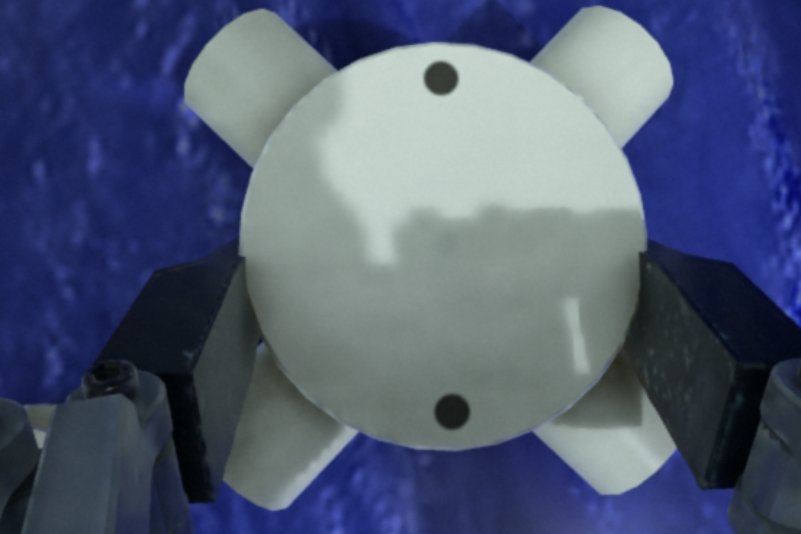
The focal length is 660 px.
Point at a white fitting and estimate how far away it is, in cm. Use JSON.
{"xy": [421, 251], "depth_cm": 10.6}
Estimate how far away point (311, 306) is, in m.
0.105
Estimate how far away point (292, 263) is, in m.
0.105
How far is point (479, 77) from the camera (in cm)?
10.8
